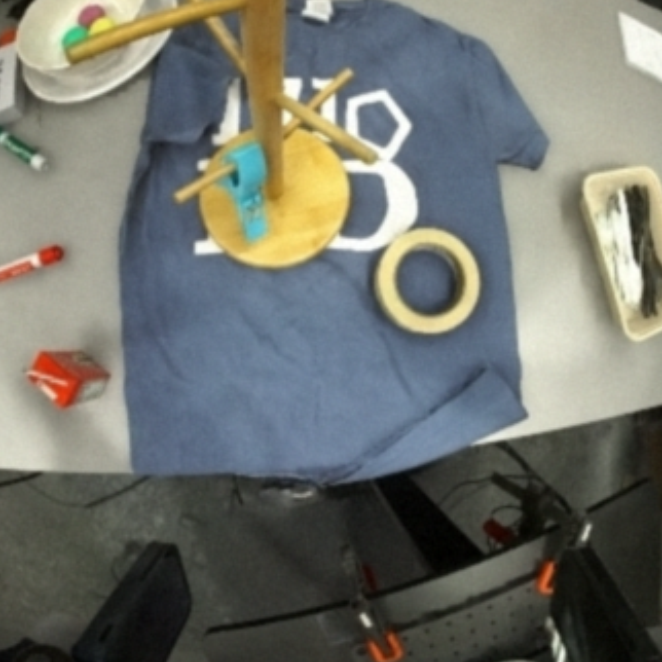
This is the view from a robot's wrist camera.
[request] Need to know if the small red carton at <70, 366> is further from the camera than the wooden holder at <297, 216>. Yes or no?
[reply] no
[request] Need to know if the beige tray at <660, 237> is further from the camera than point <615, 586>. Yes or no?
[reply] yes
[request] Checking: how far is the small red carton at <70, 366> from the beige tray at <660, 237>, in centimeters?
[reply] I get 74.1 cm.
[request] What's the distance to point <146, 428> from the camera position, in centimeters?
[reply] The depth is 44.8 cm.
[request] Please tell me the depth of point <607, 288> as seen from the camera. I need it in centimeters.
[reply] 49.7 cm.
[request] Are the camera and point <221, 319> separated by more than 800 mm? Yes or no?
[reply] no
